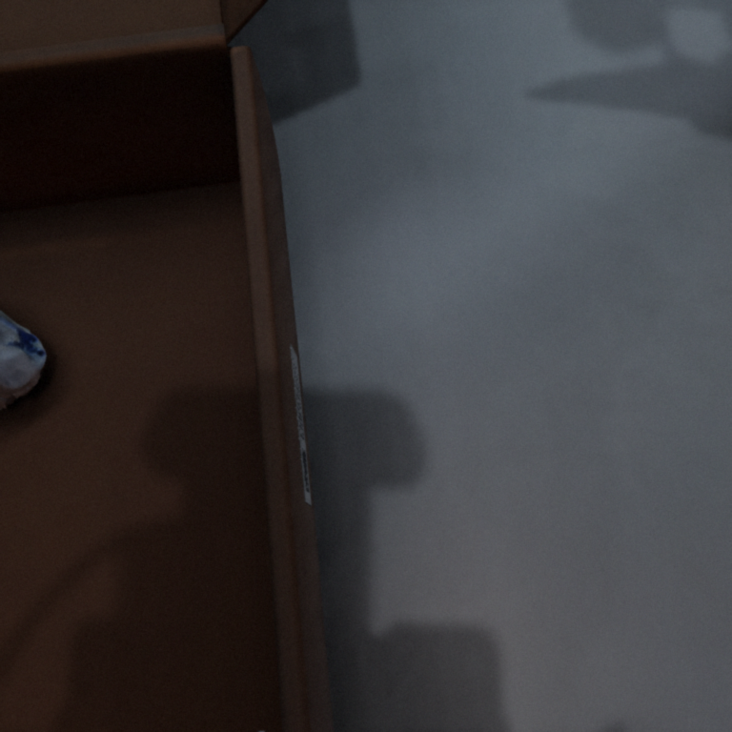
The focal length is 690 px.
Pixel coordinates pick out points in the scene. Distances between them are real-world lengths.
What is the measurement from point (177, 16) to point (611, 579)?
19.8 centimetres

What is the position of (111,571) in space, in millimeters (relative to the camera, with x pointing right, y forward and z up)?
(-75, 204, -60)

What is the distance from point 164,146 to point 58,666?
6.20 inches

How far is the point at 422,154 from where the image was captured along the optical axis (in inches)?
9.48

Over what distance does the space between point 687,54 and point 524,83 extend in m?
0.06

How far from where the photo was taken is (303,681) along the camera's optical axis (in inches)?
5.46

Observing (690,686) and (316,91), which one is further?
(316,91)

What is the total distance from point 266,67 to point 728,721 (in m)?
0.26

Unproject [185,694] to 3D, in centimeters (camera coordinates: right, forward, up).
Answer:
(-5.0, 19.3, -9.2)

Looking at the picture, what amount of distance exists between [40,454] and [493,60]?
20.4 centimetres

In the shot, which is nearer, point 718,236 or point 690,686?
point 690,686

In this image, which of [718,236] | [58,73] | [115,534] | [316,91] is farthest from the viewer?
[316,91]

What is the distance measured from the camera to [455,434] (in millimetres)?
214

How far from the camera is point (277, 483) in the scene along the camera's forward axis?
0.15 meters

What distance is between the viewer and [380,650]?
0.653 feet

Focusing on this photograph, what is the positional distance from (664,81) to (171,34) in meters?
0.17

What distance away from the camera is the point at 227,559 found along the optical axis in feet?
0.67

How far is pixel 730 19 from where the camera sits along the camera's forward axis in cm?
25.0

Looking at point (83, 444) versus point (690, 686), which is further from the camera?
point (83, 444)

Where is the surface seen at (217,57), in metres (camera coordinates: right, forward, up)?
(-0.040, 0.186, 0.083)

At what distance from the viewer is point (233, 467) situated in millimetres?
211

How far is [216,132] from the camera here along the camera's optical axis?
214 mm

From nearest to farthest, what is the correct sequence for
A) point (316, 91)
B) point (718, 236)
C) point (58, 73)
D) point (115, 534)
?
point (58, 73) → point (115, 534) → point (718, 236) → point (316, 91)
